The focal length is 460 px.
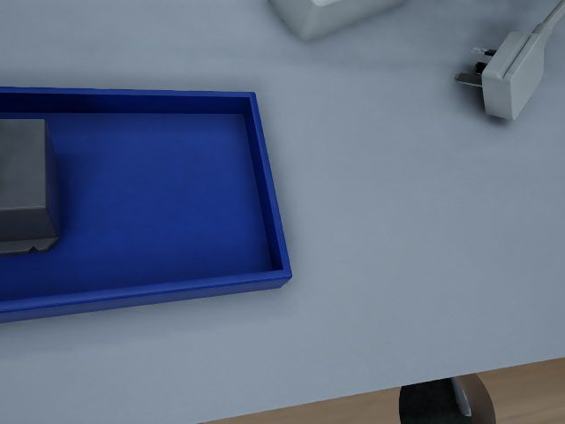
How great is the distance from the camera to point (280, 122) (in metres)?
0.22

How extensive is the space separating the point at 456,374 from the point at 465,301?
0.109 feet

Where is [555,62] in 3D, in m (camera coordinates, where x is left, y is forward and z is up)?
(-0.177, 0.303, 0.097)

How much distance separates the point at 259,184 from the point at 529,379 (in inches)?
6.42

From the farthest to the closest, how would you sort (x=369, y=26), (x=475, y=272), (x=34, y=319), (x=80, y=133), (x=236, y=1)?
(x=369, y=26) > (x=236, y=1) > (x=475, y=272) > (x=80, y=133) > (x=34, y=319)

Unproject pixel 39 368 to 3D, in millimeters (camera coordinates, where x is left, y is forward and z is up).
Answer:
(79, 151, -51)

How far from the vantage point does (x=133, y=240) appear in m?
0.17

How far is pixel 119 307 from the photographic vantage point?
16.4 centimetres

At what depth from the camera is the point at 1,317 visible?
0.14m

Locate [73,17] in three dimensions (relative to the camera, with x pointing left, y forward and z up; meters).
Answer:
(0.094, 0.209, 0.088)

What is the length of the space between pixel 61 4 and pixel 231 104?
9.2cm

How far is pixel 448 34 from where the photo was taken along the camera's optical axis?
282mm

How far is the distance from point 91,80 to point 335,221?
0.401 ft

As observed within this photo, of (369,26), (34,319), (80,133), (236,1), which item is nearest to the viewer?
(34,319)

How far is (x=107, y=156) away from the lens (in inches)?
7.20

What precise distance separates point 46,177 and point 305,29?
0.15 m

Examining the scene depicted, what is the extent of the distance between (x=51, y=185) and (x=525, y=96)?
0.779ft

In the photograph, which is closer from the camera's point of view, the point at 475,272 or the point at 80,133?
the point at 80,133

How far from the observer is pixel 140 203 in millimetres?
179

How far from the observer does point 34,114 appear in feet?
0.59

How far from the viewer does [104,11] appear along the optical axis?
215 millimetres

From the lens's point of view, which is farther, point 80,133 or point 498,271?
point 498,271

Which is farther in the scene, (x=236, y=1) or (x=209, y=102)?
(x=236, y=1)
